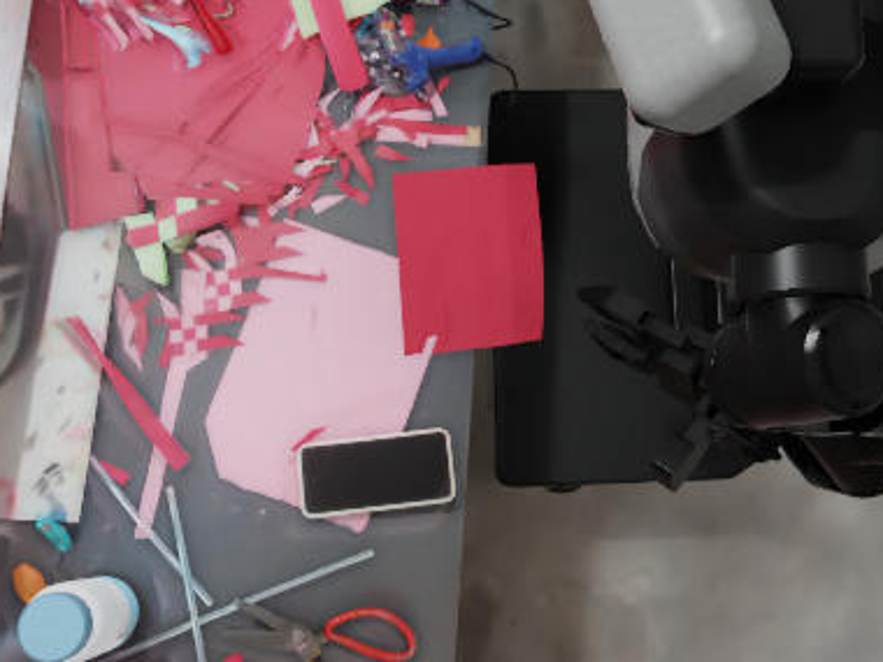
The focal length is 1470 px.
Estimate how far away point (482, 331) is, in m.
1.673
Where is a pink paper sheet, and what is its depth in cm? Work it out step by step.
Pixel: (289, 372)
Opposite edges: (274, 498), (373, 248)
Span in pixels = √((373 - 274)² + (498 - 248)²) = 269 px
Physical span ≈ 29.7 cm
Distance from the camera = focal length · physical span / span in pixels = 1470 · 29.7 / 269 = 162.3 cm
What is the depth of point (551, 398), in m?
2.083
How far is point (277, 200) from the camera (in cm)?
167.7
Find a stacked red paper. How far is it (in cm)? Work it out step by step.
Pixel: (147, 68)
Opposite edges: (97, 81), (289, 28)
Span in pixels = √((289 - 97)² + (81 - 28)²) = 199 px
Physical span ≈ 22.6 cm
Distance from the camera = focal length · physical span / span in pixels = 1470 · 22.6 / 199 = 166.9 cm
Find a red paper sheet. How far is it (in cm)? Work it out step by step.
Pixel: (472, 282)
Opposite edges: (464, 167), (476, 348)
Span in pixels = √((476 - 464)² + (348 - 167)²) = 181 px
Physical span ≈ 21.1 cm
Distance from the camera = focal length · physical span / span in pixels = 1470 · 21.1 / 181 = 171.4 cm
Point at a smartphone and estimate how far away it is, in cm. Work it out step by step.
Pixel: (389, 472)
Opposite edges: (300, 482), (452, 464)
Span in pixels = √((452 - 300)² + (482 - 464)²) = 153 px
Physical span ≈ 16.7 cm
Distance from the camera = focal length · physical span / span in pixels = 1470 · 16.7 / 153 = 160.5 cm
